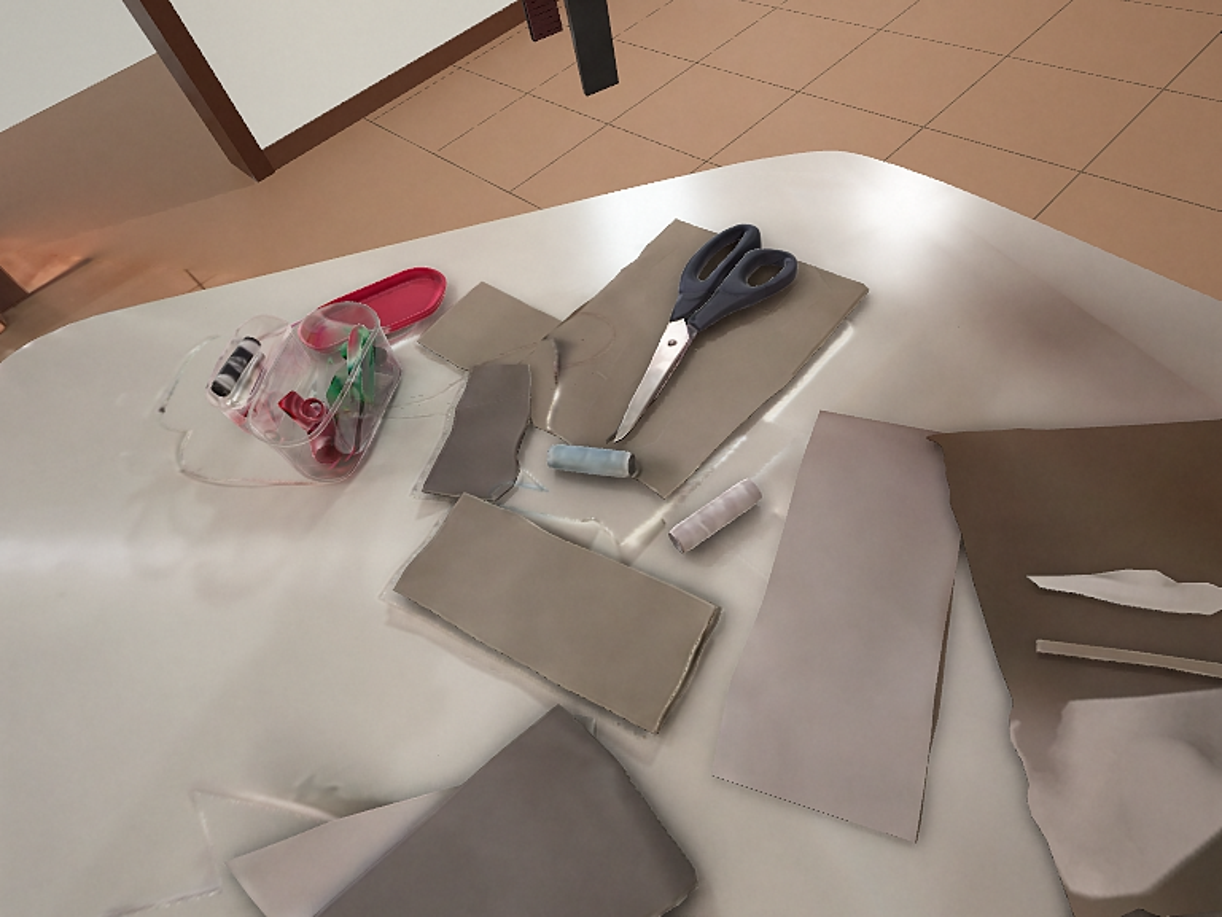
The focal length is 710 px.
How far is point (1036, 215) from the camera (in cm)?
160.4
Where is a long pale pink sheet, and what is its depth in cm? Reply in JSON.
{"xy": [867, 586], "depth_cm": 35.8}
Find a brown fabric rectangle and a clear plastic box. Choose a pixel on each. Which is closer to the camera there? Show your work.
Brown fabric rectangle: at (635, 629), depth ≈ 36.5 cm
Clear plastic box: at (314, 338), depth ≈ 50.8 cm
Comparison: 36.5 < 50.8
Answer: brown fabric rectangle
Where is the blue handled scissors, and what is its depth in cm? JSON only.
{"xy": [723, 290], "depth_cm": 48.8}
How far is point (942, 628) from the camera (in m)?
0.338
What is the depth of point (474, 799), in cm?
32.2
